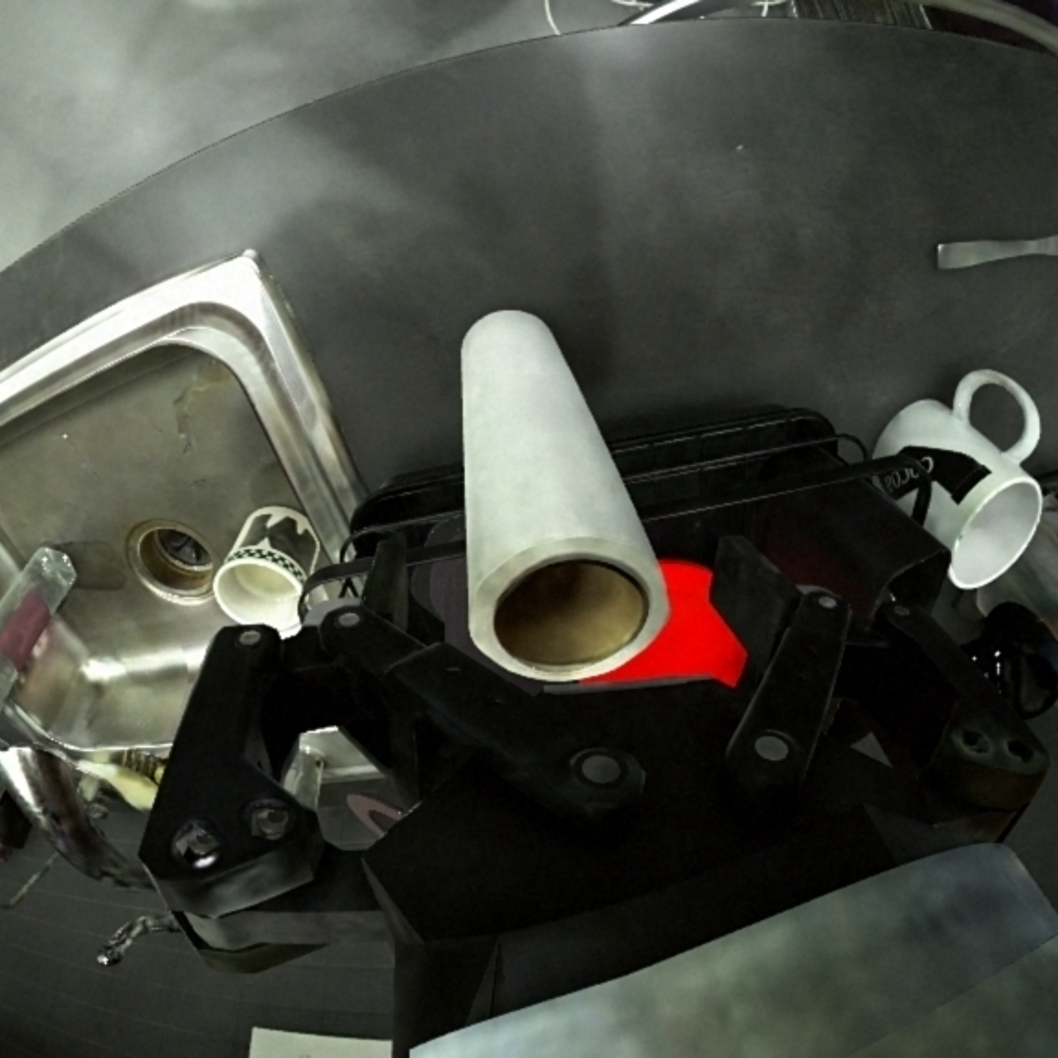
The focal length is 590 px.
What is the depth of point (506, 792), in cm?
7.4
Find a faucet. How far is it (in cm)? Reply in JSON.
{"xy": [83, 840], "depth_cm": 29.4}
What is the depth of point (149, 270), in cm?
28.0
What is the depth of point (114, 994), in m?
0.46
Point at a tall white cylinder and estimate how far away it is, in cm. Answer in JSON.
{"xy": [540, 478], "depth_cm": 15.5}
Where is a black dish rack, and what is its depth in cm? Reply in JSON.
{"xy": [849, 472], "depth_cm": 21.3}
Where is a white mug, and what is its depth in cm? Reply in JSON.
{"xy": [994, 487], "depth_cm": 23.9}
